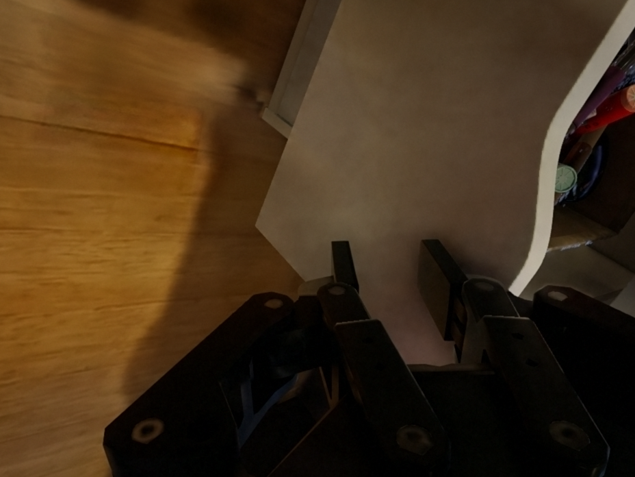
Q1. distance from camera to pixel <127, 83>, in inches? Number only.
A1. 19.2

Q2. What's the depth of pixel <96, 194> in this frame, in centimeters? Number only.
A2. 54.1

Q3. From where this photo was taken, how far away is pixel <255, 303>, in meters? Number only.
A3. 0.117

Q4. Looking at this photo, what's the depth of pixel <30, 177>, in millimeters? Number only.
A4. 485

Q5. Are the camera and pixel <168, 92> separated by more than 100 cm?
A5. no

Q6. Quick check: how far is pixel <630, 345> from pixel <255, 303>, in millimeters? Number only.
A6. 92

